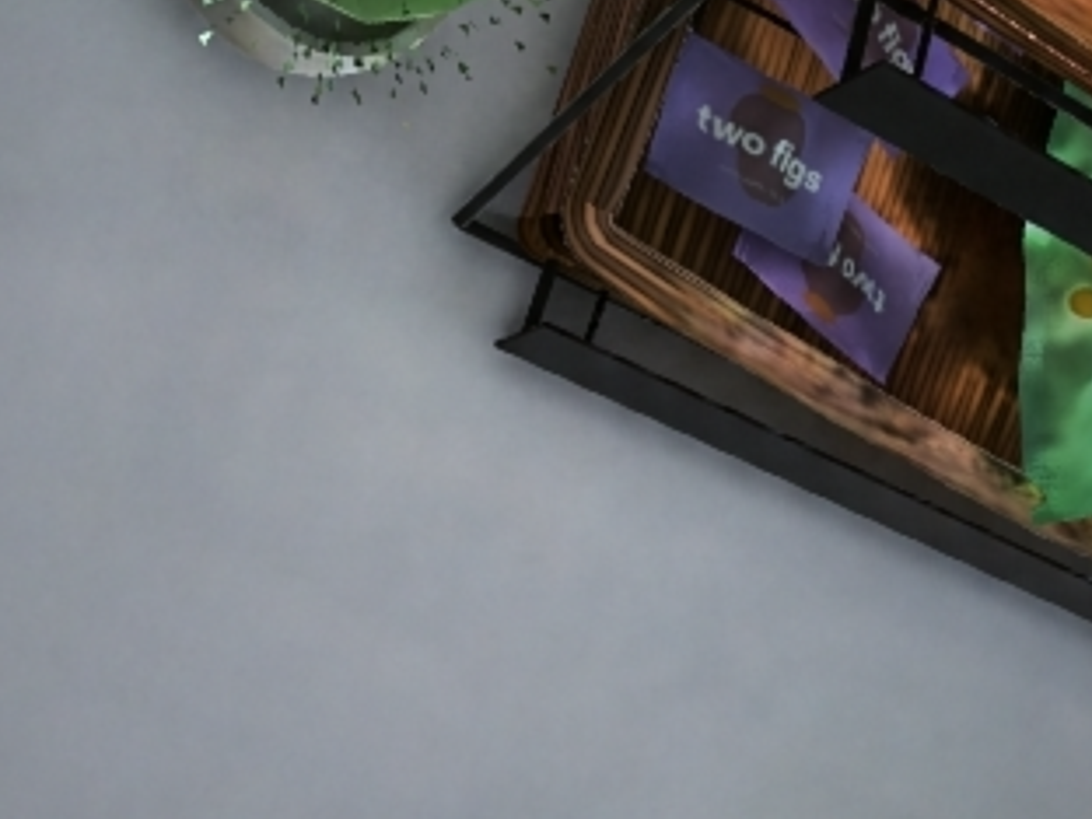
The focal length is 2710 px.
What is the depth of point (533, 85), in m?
0.827
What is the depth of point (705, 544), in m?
0.845
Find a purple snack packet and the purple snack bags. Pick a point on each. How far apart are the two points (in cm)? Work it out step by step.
Purple snack packet: at (876, 260), depth ≈ 85.5 cm
Purple snack bags: at (733, 155), depth ≈ 81.3 cm
Gap in the image plane ≈ 5.4 cm
Depth gap = 85.5 − 81.3 = 4.2 cm
Straight-line distance = √(gap in the image plane² + depth gap²) = √(5.4² + 4.2²) = 6.8 cm
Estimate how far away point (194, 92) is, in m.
0.767
